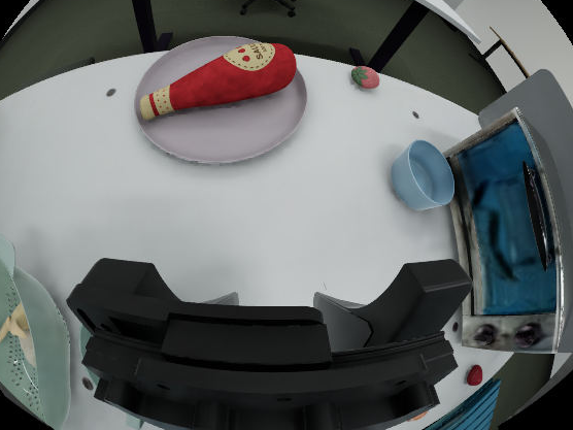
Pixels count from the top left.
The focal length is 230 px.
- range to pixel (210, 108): 29.4 centimetres
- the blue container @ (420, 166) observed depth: 36.3 centimetres
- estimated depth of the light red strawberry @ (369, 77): 35.7 centimetres
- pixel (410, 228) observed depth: 33.0 centimetres
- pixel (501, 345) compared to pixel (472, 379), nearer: pixel (501, 345)
